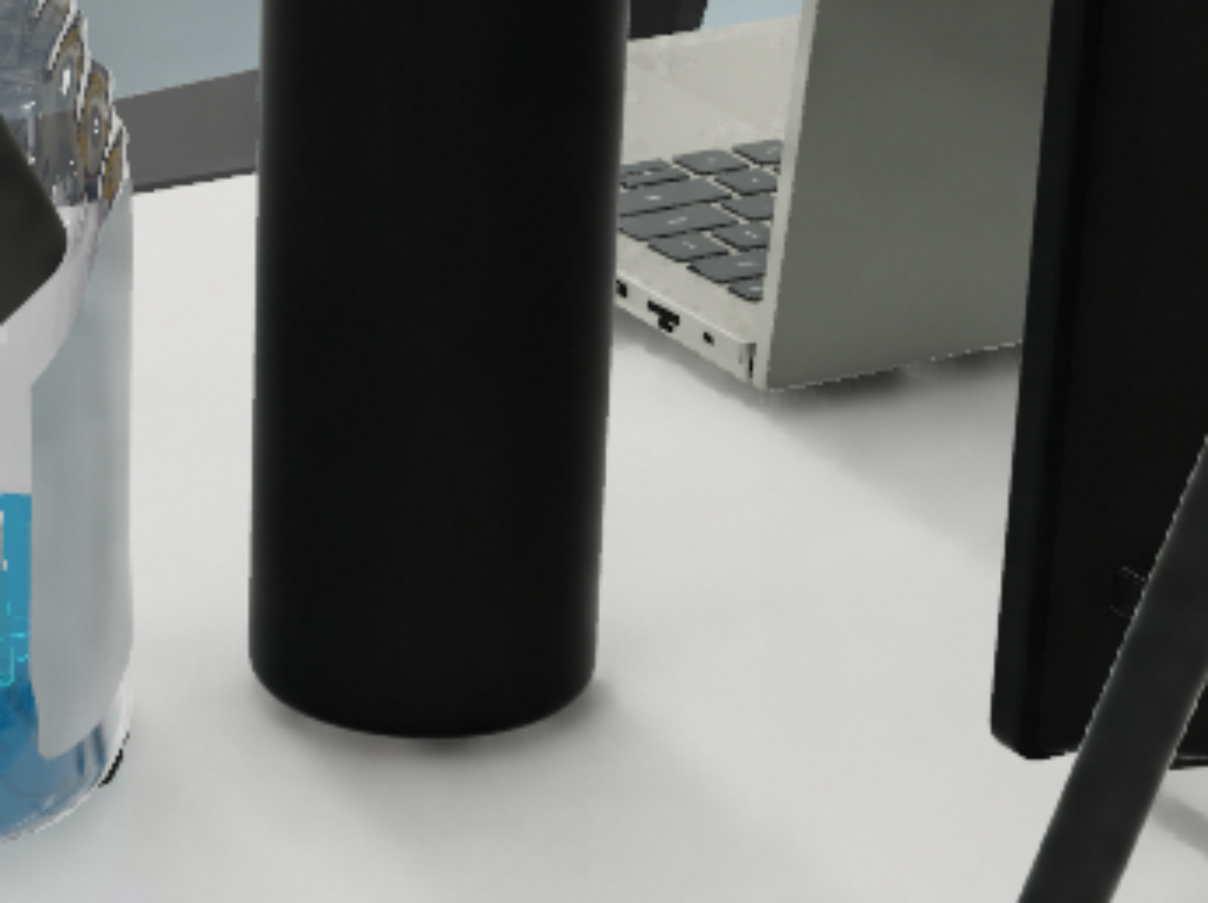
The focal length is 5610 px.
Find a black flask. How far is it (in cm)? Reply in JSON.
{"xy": [365, 558], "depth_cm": 118.8}
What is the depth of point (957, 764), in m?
1.209
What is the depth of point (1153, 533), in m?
1.087
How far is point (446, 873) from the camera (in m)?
1.153
